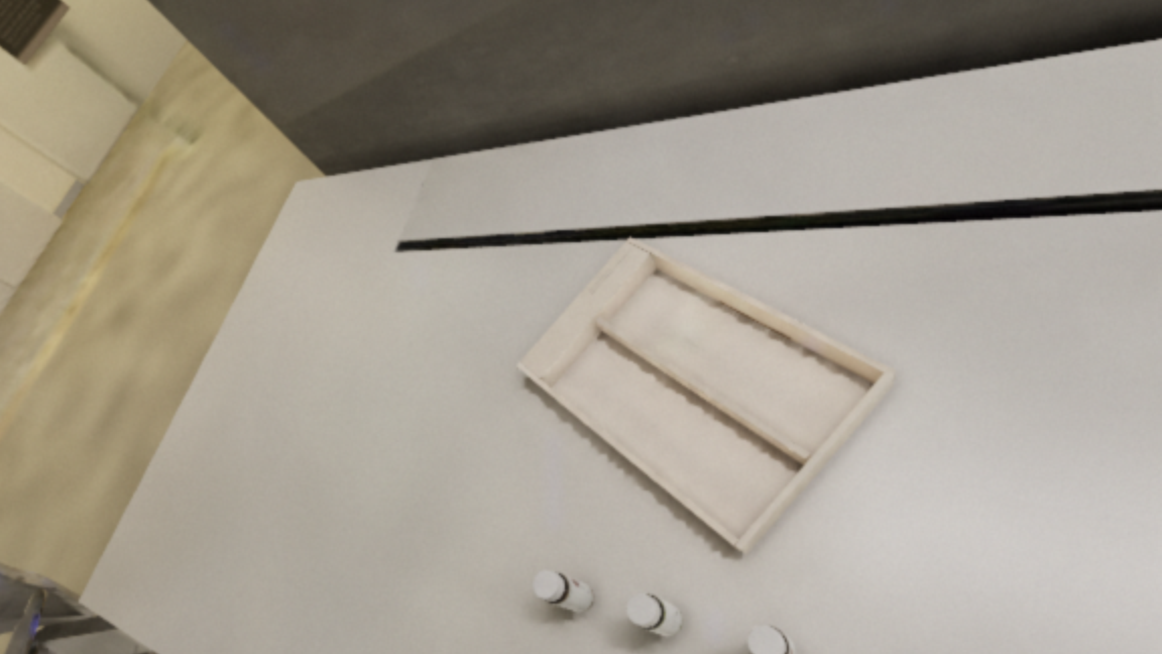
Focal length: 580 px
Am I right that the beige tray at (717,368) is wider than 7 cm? yes
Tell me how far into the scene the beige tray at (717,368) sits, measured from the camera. about 53.6 cm
